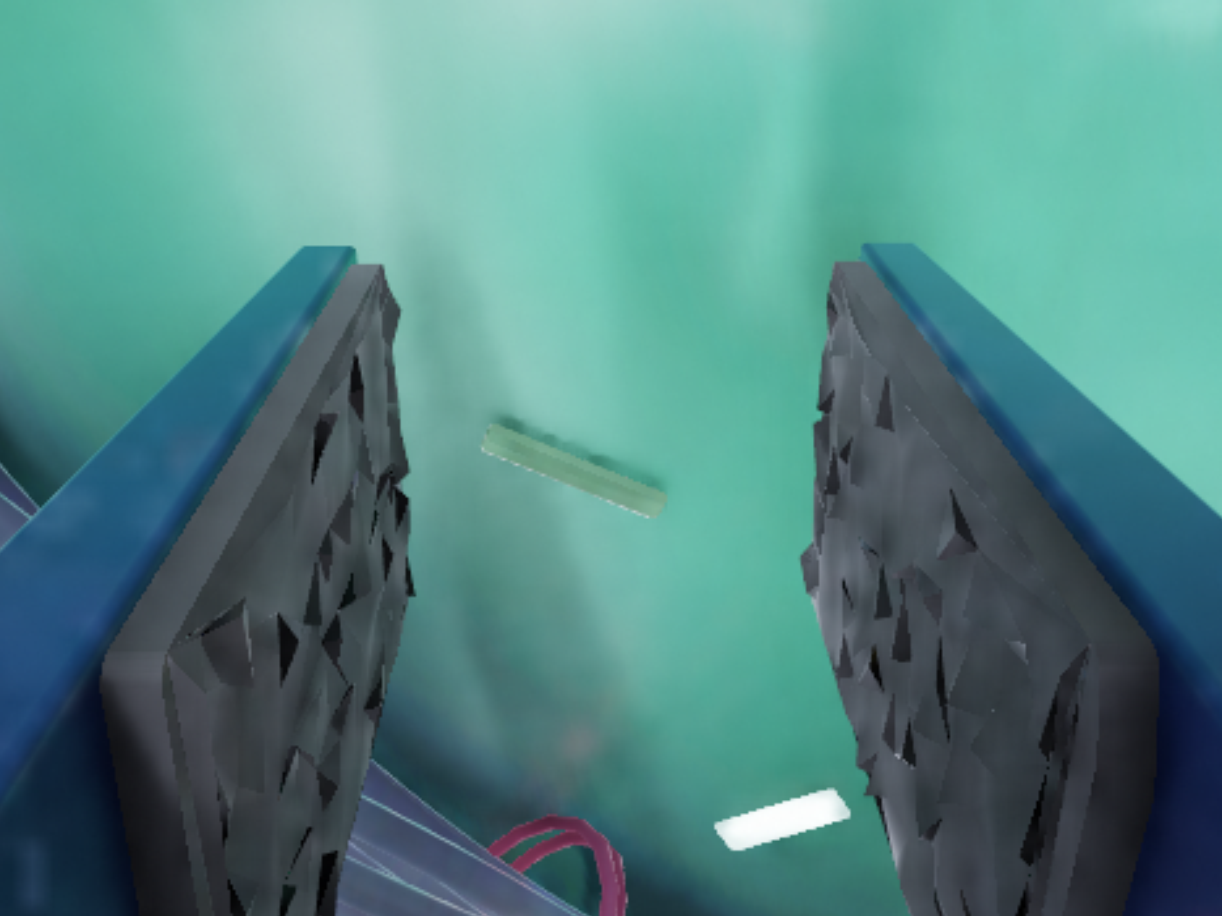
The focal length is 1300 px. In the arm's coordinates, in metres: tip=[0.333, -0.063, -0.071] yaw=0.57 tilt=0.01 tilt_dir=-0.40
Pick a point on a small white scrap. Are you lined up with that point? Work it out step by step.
Small white scrap: at (796, 820)
Spot straight below the gripper: (603, 319)
Gap right in the picture ≈ 0.020 m
Gap up in the picture ≈ -0.054 m
Picture right, in the arm's axes = (cos(yaw), sin(yaw)) = (cos(0.57), sin(0.57)) = (0.842, 0.540)
Picture up, in the arm's axes = (-sin(yaw), cos(yaw)) = (-0.540, 0.842)
Move = gap right × picture right + gap up × picture up = 0.020 × (0.842, 0.540) + (-0.054) × (-0.540, 0.842) = (0.046, -0.035) m
Goal = tip + move = (0.333, -0.063) + (0.046, -0.035) = (0.379, -0.098) m
Distance to move = √(0.046² + (-0.035)²) = 0.058 m
Lined up (within 0.02 m)? 0.058 ≥ 0.02, so no
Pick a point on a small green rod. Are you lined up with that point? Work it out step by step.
Small green rod: at (571, 477)
Spot straight below the gripper: (603, 319)
Gap right in the picture ≈ -0.003 m
Gap up in the picture ≈ -0.014 m
Picture right, in the arm's axes = (cos(yaw), sin(yaw)) = (cos(0.57), sin(0.57)) = (0.842, 0.540)
Picture up, in the arm's axes = (-sin(yaw), cos(yaw)) = (-0.540, 0.842)
Move = gap right × picture right + gap up × picture up = -0.003 × (0.842, 0.540) + (-0.014) × (-0.540, 0.842) = (0.005, -0.013) m
Goal = tip + move = (0.333, -0.063) + (0.005, -0.013) = (0.338, -0.076) m
Distance to move = √(0.005² + (-0.013)²) = 0.014 m
Lined up (within 0.02 m)? 0.014 < 0.02, so yes
